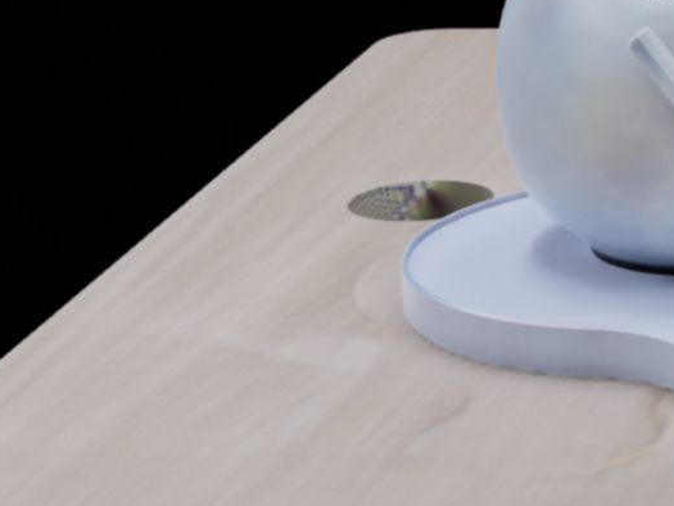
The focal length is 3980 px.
Query: how far away is point (560, 9) from the white peg stand at (538, 278)
Tell me briefly.
Result: It's about 8.6 cm.
Query: Along the viewing direction, how far away is point (666, 67)? Tell me briefly.
Result: Its depth is about 109.1 cm.
Query: From this vantage point, how far off is the white peg stand at (538, 278)? Tell me briefly.
Result: Estimated at 121.4 cm.
Query: What's the range from the camera to point (512, 158)? Tell me briefly.
Result: Looks like 121.6 cm.
Query: Point (444, 263) — depth? Tell me briefly.
Result: It's about 123.6 cm away.
Query: What's the distance to point (460, 288) from the camera position? Tell me briefly.
Result: 121.0 cm, roughly.
Query: Say the depth of point (566, 25). Tell me briefly.
Result: 117.8 cm, roughly.
